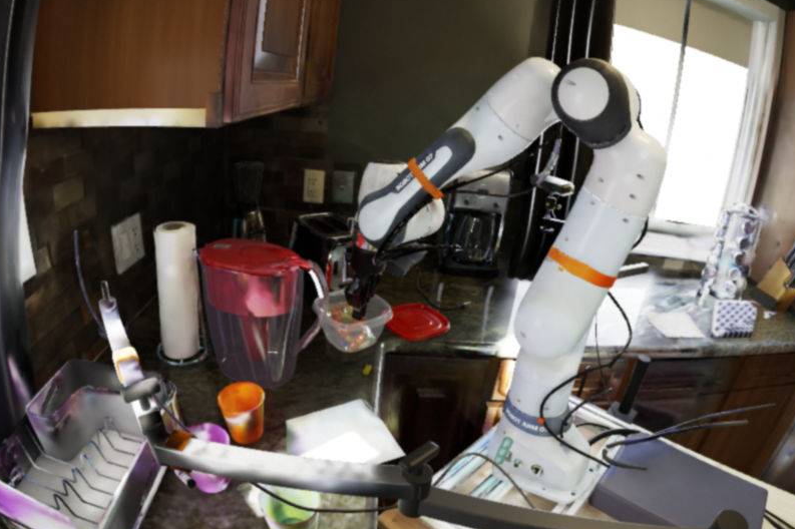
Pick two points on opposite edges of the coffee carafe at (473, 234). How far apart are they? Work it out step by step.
Actual span ~ 16.1 cm
Endpoints: (470, 261), (477, 211)
Span in the image = sqrt((477 - 470)**2 + (261 - 211)**2) = 50 px
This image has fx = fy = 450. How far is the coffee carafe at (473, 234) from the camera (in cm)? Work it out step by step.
Distance = focal length * actual span / span in the image = 450 * 16.1 / 50 = 144.9 cm
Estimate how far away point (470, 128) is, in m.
0.669
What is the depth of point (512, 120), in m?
0.647
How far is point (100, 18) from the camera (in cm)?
47.4
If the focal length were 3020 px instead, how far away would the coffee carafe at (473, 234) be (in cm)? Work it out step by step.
Distance = focal length * actual span / span in the image = 3020 * 16.1 / 50 = 972.4 cm
